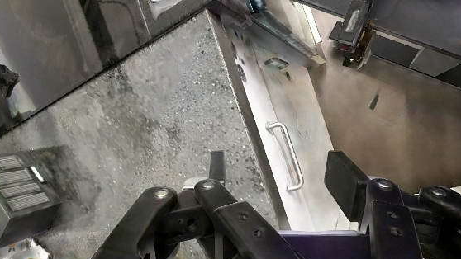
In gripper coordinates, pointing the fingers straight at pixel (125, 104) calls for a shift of 164 mm left and 32 mm down.
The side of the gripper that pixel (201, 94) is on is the left.
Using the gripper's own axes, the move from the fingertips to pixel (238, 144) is 8 mm left, 58 mm down and 170 mm forward.
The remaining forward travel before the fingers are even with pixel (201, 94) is 206 mm.
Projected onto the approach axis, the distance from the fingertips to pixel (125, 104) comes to 260 mm.
